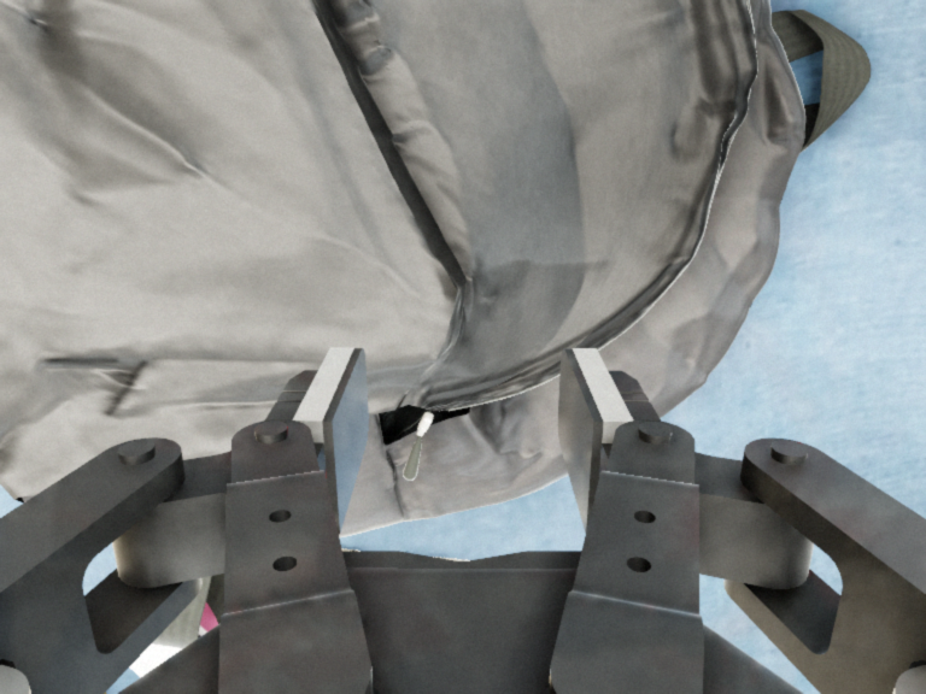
[request] I need to line up with the spot at (x=192, y=95). How far sideways?
[A] left 9.5 centimeters
[B] right 9.5 centimeters
[reply] [A] left 9.5 centimeters
[request] In a straight line, how far is the spot at (x=40, y=398) from the fingertips?
[A] 44.4 centimeters
[B] 22.3 centimeters
[C] 5.6 centimeters
[D] 11.2 centimeters
[reply] [B] 22.3 centimeters
[request] Given the gripper's current pointing direction, how far ahead of the fingertips is the spot at (x=544, y=189)?
[A] 41.2 centimeters
[B] 24.5 centimeters
[C] 14.6 centimeters
[D] 69.2 centimeters
[reply] [C] 14.6 centimeters
[request] With depth held fixed, what translation aligns the gripper with the spot at (x=544, y=189)?
[A] right 3.1 centimeters; up 2.1 centimeters
[B] left 3.1 centimeters; down 2.1 centimeters
[C] right 3.1 centimeters; down 2.1 centimeters
[D] left 3.1 centimeters; up 2.1 centimeters
[reply] [A] right 3.1 centimeters; up 2.1 centimeters
